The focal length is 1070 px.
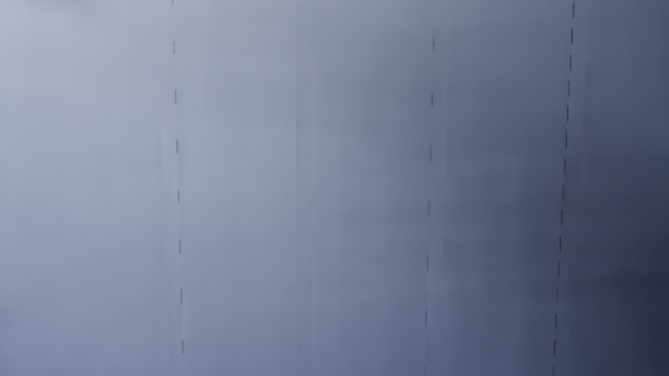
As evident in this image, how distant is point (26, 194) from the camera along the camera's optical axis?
0.277 feet

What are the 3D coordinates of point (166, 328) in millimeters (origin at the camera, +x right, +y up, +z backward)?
(-14, -12, -88)

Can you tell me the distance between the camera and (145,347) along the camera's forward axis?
0.289ft

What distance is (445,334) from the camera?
0.291ft

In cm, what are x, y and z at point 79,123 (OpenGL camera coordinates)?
(-2.0, 0.5, -8.3)

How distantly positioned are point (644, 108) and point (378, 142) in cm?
2.1

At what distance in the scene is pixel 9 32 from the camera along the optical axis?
81mm

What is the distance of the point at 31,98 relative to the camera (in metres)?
0.082

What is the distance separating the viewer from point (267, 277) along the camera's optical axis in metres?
0.087

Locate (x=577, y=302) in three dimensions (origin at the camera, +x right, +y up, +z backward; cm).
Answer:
(2.0, -0.9, -8.8)

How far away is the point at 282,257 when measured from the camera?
0.284 ft

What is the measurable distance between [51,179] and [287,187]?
0.019 meters

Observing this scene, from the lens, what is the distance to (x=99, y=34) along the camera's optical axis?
81mm

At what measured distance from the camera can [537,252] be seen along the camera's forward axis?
0.087 m

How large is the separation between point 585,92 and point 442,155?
0.012 m

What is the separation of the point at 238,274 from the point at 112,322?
0.011 m
